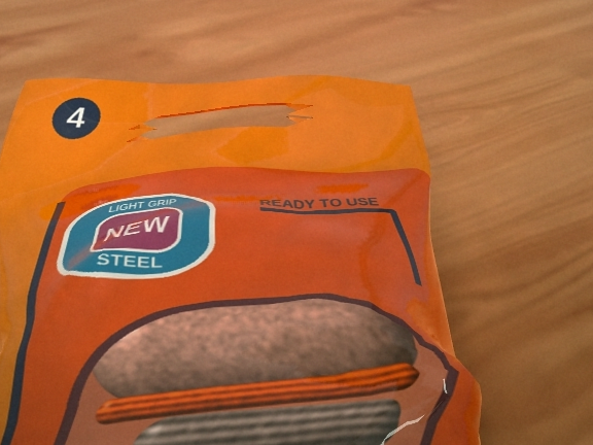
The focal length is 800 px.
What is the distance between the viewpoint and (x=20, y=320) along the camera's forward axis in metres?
0.110

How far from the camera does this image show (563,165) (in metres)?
0.193

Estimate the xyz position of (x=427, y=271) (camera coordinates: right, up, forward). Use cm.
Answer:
(2.0, -0.8, 12.5)

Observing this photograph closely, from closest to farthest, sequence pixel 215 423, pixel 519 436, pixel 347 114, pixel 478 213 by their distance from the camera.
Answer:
pixel 215 423
pixel 519 436
pixel 347 114
pixel 478 213

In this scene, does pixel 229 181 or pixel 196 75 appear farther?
pixel 196 75

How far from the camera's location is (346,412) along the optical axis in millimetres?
95

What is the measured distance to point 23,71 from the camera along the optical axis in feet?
0.775

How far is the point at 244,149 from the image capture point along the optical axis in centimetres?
14.4

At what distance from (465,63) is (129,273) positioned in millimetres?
161

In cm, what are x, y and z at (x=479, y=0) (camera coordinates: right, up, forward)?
(6.6, 8.0, 29.1)

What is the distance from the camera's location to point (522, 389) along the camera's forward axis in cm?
13.3

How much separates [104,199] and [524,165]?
4.19 inches

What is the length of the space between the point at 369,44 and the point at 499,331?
0.135 m

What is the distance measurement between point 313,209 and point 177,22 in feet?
0.524

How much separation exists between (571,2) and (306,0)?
3.74 inches

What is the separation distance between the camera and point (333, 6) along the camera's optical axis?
285 millimetres

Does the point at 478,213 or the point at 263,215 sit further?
the point at 478,213

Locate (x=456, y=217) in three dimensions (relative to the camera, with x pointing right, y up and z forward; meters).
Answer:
(0.035, 0.001, 0.174)

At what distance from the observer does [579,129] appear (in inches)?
8.22

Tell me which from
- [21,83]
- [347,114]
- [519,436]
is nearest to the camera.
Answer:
[519,436]

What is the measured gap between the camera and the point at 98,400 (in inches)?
3.79

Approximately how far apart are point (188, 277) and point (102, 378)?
21 millimetres

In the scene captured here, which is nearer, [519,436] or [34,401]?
[34,401]
